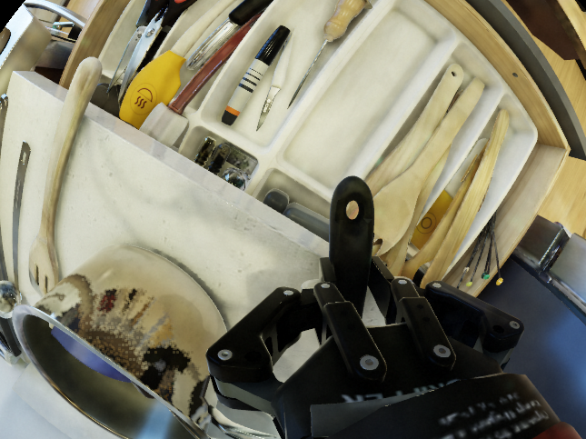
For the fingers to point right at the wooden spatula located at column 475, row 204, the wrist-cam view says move up.
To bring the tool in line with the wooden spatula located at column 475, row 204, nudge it right.
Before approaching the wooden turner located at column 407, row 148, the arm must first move 3.6 inches to the right and 3.7 inches up.
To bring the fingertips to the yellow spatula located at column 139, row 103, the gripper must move 8.5 inches to the left, 6.1 inches up and 3.8 inches forward.
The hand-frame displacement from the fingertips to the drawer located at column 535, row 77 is 9.9 inches to the right, 8.2 inches up and 2.1 inches forward.
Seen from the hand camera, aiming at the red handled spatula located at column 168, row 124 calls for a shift up.
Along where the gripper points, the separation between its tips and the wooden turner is 4.8 inches.
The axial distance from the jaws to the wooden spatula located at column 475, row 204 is 5.0 inches.
